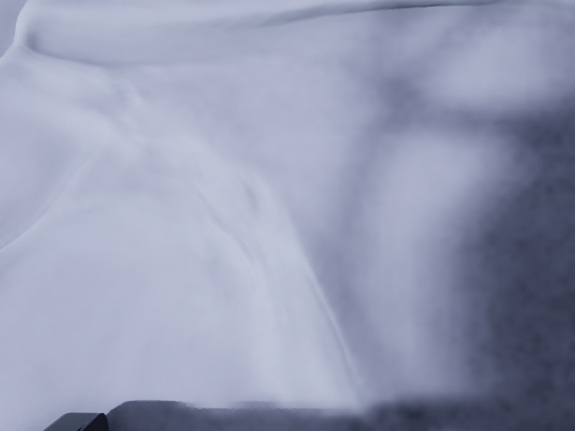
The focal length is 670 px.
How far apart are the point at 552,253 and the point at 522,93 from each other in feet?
0.159

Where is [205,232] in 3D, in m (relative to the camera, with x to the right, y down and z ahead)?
(-0.018, 0.004, 0.147)

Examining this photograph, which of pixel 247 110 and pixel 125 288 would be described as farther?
pixel 247 110

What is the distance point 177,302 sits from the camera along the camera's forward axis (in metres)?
0.141

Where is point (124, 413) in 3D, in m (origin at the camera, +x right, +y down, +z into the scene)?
(-0.030, 0.037, 0.128)

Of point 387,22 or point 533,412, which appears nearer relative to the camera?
point 533,412

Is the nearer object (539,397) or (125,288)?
(539,397)

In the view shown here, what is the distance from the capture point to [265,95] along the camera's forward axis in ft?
0.552

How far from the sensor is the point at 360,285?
0.438ft

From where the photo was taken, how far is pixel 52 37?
184 millimetres

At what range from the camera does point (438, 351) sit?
0.411ft

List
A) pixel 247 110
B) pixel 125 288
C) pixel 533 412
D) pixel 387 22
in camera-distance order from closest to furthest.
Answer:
1. pixel 533 412
2. pixel 125 288
3. pixel 247 110
4. pixel 387 22

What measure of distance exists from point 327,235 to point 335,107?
0.038m

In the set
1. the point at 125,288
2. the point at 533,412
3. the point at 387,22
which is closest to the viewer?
the point at 533,412

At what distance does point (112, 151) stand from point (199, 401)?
65mm

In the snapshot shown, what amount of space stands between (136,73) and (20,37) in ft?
0.105

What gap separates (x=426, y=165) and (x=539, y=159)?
0.026 metres

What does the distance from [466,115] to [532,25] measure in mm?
45

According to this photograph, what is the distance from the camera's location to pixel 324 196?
147mm

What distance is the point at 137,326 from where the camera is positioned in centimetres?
13.8

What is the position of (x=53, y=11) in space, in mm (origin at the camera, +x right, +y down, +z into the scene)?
(-62, -54, 183)

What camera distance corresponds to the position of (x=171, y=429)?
4.94 inches

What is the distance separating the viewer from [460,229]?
14.1cm
